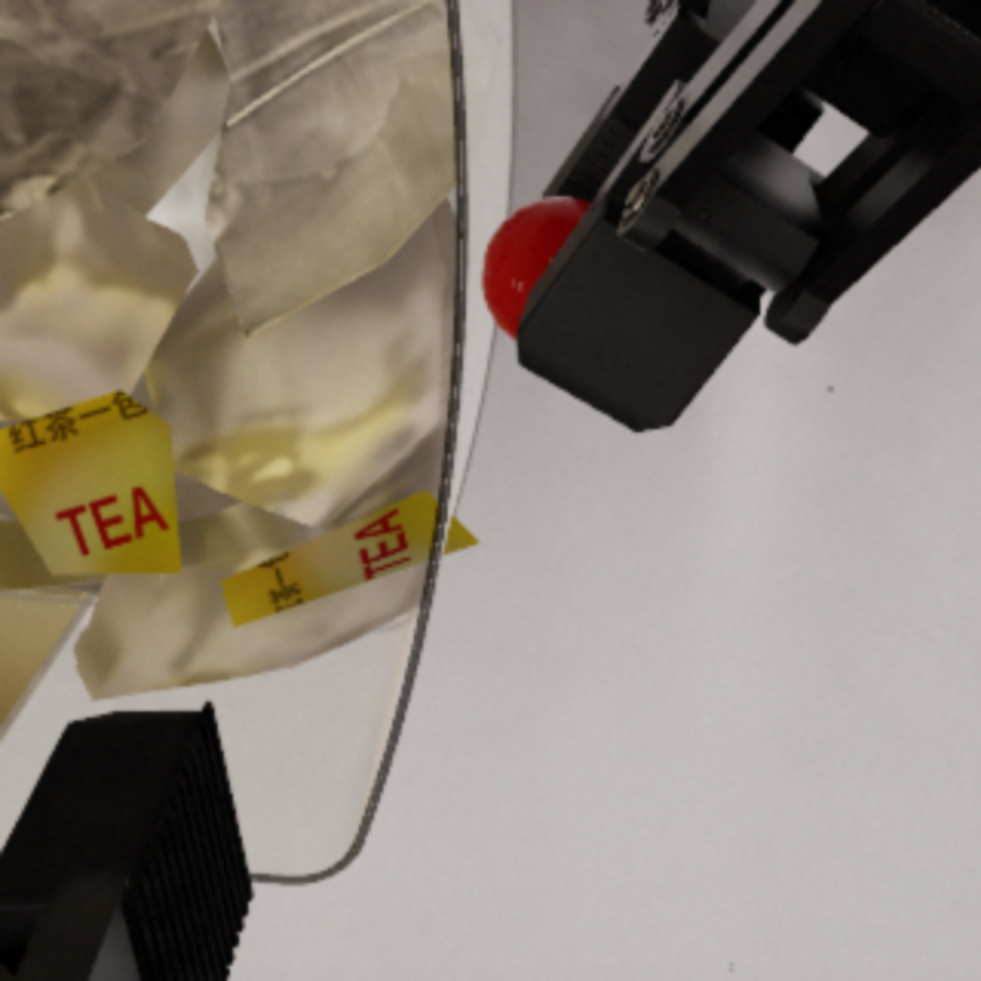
- The spot at pixel (856, 114) closer than 10 centimeters to the fingertips?
- yes
- How far are you from the spot at pixel (706, 7)? Measure from the fingertips. In cm, please. Reply in plain English.
- Straight-line range from the fingertips to the spot at pixel (706, 7): 9.7 centimeters.
